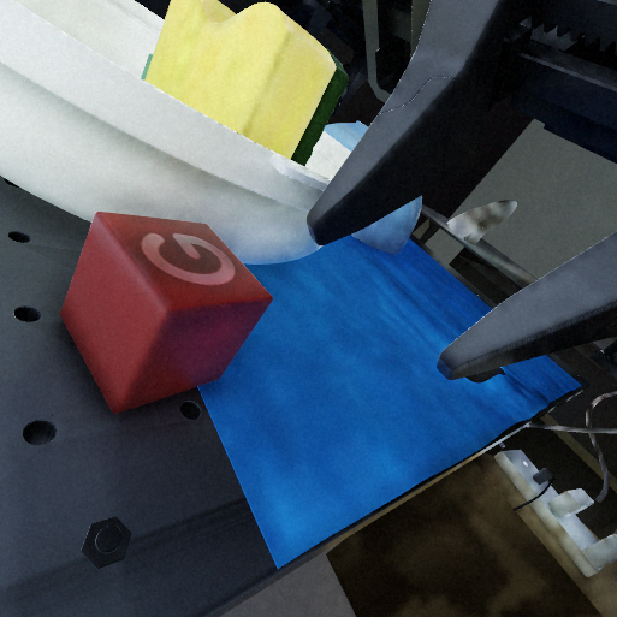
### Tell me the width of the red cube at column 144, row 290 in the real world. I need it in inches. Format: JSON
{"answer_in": 1.6}

